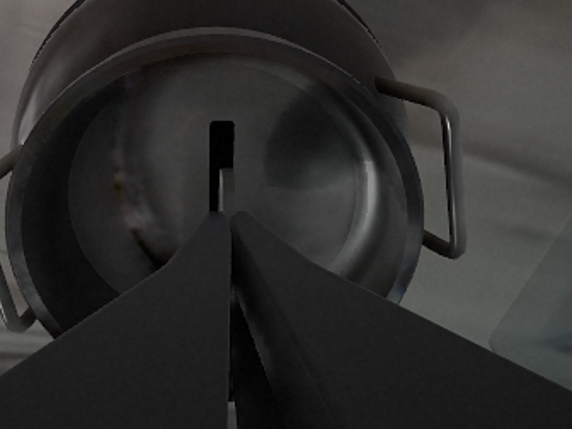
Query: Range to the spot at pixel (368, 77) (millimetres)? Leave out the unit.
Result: 127
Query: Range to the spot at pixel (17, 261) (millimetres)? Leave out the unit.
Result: 113
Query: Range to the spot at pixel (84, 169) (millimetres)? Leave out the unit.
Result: 124
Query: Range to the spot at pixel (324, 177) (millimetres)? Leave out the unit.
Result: 132
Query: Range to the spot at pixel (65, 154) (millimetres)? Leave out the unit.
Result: 121
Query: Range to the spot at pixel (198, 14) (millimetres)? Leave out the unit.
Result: 115
